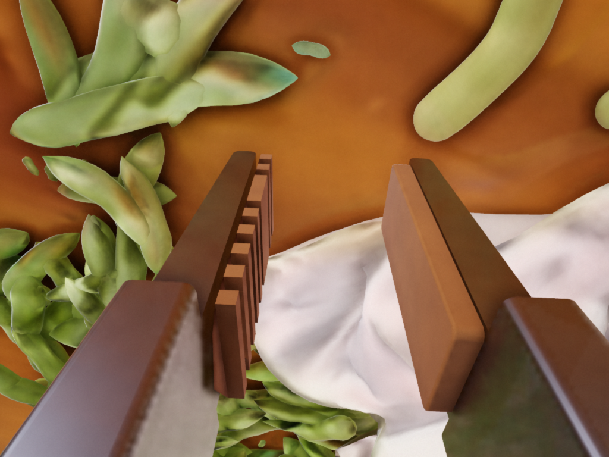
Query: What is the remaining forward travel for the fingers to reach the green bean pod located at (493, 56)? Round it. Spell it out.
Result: Three centimetres.
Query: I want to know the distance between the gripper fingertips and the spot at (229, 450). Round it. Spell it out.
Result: Eighteen centimetres.
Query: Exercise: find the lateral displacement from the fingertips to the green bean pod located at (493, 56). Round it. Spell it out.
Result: Four centimetres right.
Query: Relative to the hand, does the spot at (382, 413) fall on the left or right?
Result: Right.
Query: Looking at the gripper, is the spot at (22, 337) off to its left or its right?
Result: Left.
